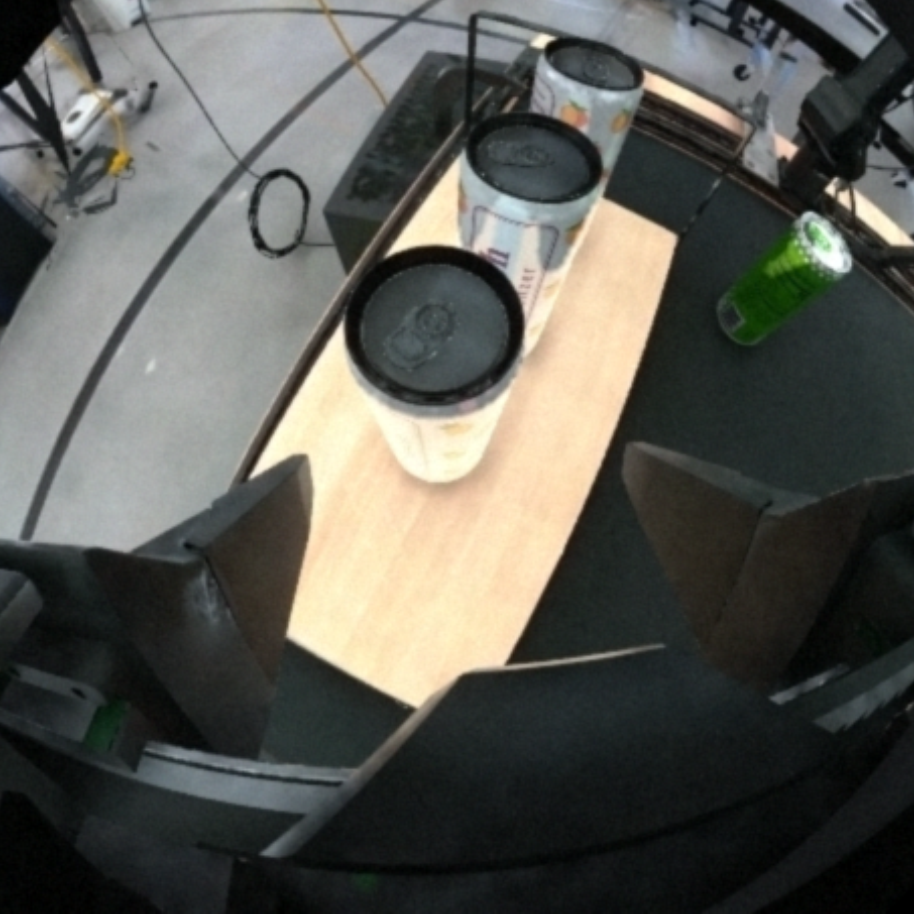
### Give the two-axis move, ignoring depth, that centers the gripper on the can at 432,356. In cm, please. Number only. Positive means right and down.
-0.9, -2.0

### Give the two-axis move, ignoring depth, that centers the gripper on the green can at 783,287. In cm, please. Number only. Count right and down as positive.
+25.3, -4.4

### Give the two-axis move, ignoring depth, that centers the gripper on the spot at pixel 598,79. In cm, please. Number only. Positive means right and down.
+7.4, -14.1

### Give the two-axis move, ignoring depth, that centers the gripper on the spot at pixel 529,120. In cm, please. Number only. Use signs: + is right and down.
+3.3, -10.7

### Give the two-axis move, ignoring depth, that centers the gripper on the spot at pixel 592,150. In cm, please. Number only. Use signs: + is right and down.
+5.6, -9.4

